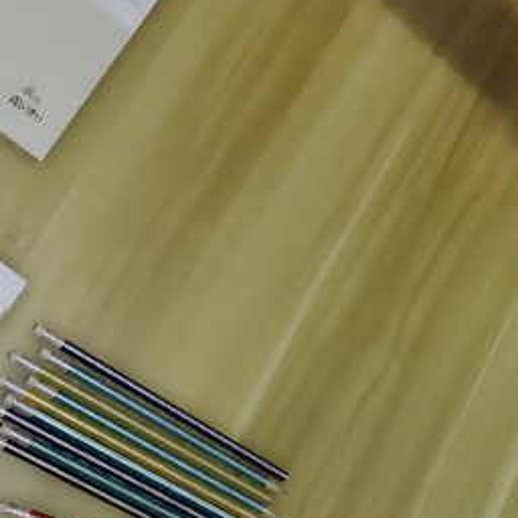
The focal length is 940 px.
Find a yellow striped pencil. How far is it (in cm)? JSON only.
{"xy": [23, 359], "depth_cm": 53.5}
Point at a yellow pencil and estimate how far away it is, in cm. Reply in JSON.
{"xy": [77, 421], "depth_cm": 54.6}
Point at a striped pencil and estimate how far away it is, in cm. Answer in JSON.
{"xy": [33, 446], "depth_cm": 53.5}
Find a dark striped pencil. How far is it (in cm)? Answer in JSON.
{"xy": [183, 506], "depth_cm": 57.0}
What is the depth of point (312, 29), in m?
0.622
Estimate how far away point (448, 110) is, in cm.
66.4
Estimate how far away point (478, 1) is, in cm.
67.4
